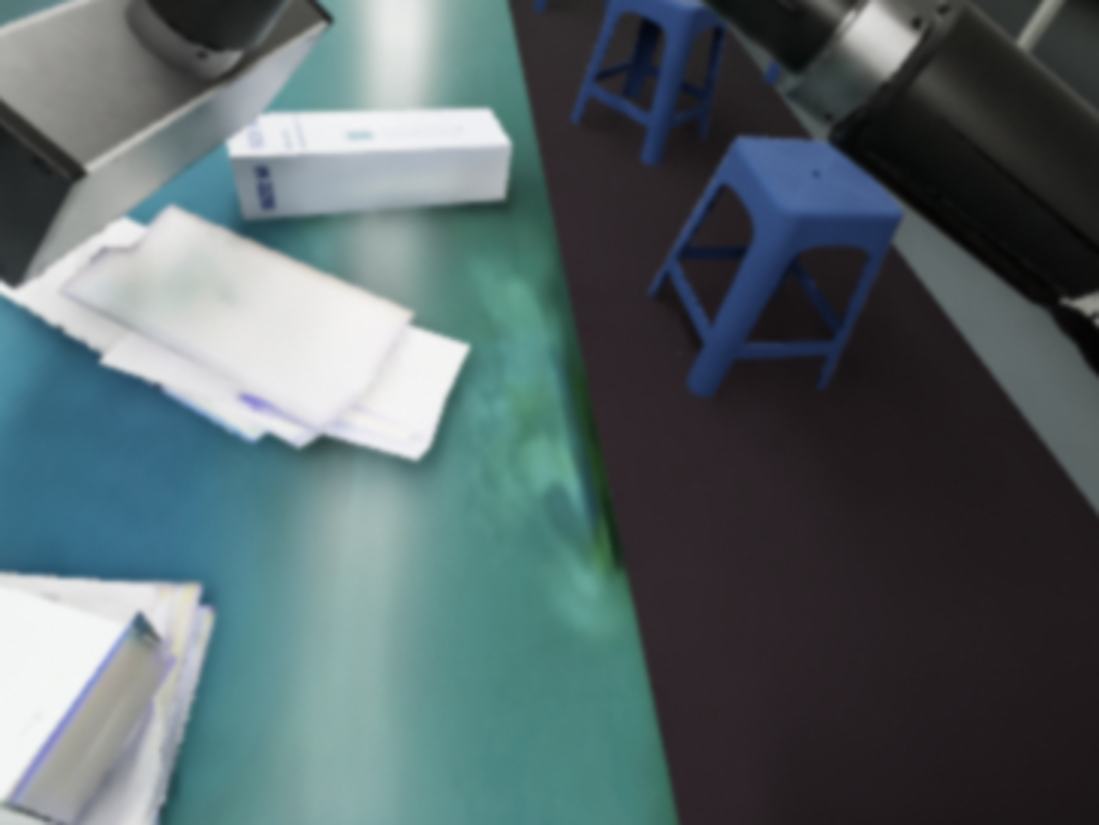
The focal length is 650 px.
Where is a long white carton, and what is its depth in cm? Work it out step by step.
Position in the image: (374, 155)
Edges: (231, 169), (511, 147)
Apparent size = √((511 - 231)² + (169 - 147)²) = 281 px
True size ≈ 17.4 cm
Depth = focal length × true size / apparent size = 650 × 17.4 / 281 = 40.2 cm
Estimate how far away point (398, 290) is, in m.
0.392
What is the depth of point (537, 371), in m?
0.368
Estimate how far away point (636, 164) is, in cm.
204.4
